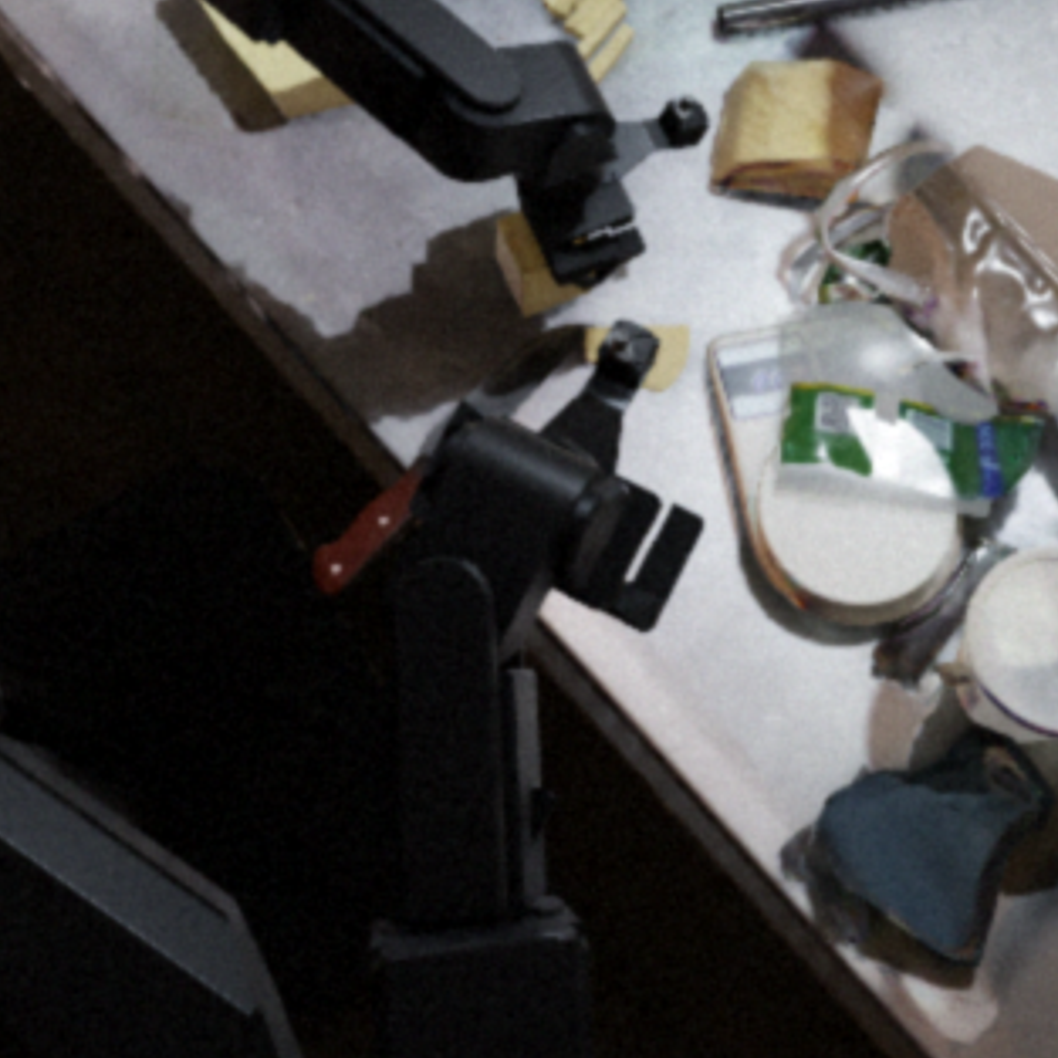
**I'd like the distance from the camera to the kitchen scale at pixel <839, 539>. Report lengths in centimeters.**
~104.6 centimetres

**I'd like the distance from the camera to the dark crumpled cloth. Report lengths in centimeters.**
~97.3 centimetres

**I'd like the distance from the camera to the plastic packet at pixel <850, 407>. Report lengths in centimeters.**
~108.1 centimetres

**What distance is there between the kitchen scale at pixel <839, 539> and the plastic packet at pixel <850, 407>, in centimeters?**
~9.6 centimetres

**I'm about to grab the plastic packet at pixel <850, 407>. How wide is it, in centimeters?**
~19.2 centimetres

